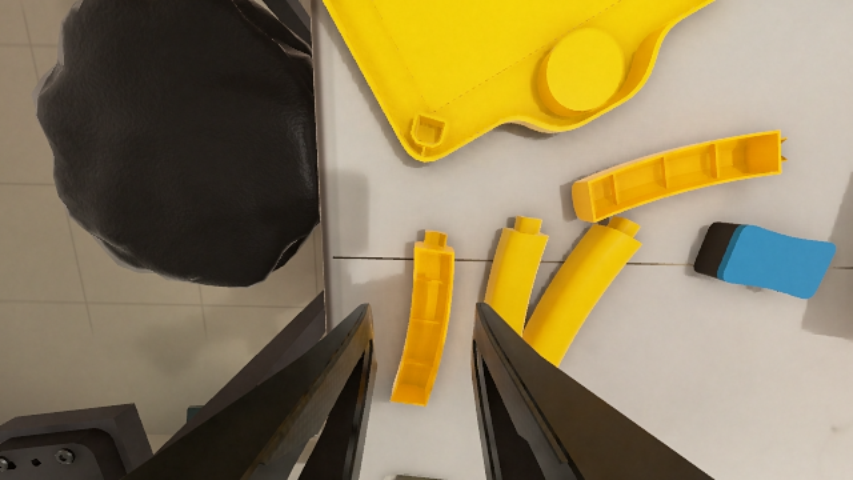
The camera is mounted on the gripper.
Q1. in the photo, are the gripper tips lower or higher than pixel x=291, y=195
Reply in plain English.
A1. In the photo, the gripper tips appear lower than pixel x=291, y=195.

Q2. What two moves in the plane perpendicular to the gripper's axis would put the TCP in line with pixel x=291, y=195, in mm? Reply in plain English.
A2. The sideways and vertical offset from the gripper's axis to pixel x=291, y=195 is 165 mm left and 45 mm down.

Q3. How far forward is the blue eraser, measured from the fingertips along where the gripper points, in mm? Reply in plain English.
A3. Only counting the approach direction, the blue eraser is forward of the fingertip plane by 43 mm.

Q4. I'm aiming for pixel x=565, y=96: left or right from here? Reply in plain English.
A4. From the hand's current position, pixel x=565, y=96 is to the right.

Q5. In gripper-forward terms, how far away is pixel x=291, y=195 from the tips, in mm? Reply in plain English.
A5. In the pointing direction, the distance still to close between the jaws and pixel x=291, y=195 is 257 mm.

